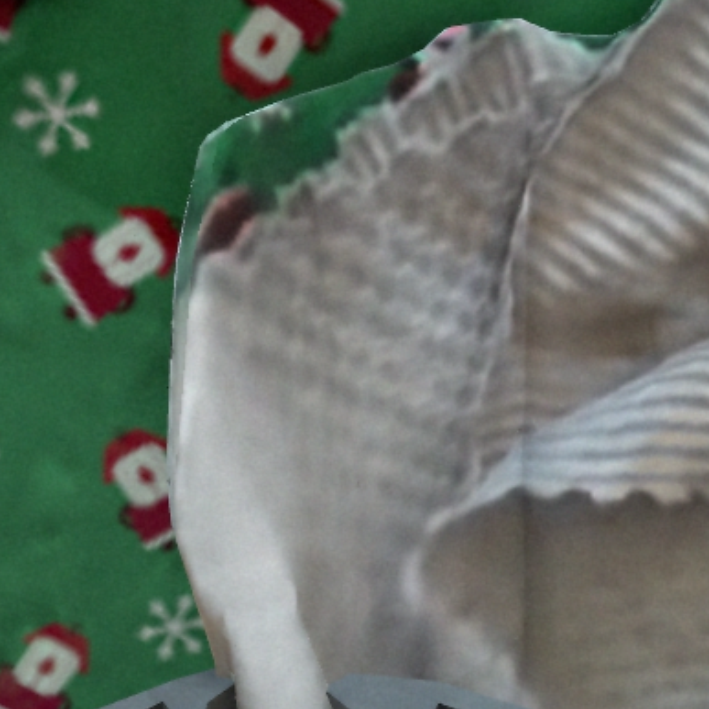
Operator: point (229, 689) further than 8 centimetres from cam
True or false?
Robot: True
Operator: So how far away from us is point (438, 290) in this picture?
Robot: 16.4 centimetres
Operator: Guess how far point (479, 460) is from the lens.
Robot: 17.3 centimetres
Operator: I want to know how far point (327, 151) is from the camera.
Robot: 14.7 centimetres
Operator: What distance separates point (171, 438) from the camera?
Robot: 12.0 centimetres
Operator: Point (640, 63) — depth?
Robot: 16.8 centimetres
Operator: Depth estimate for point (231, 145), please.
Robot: 12.9 centimetres
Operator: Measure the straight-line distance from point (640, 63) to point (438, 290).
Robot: 4.7 centimetres
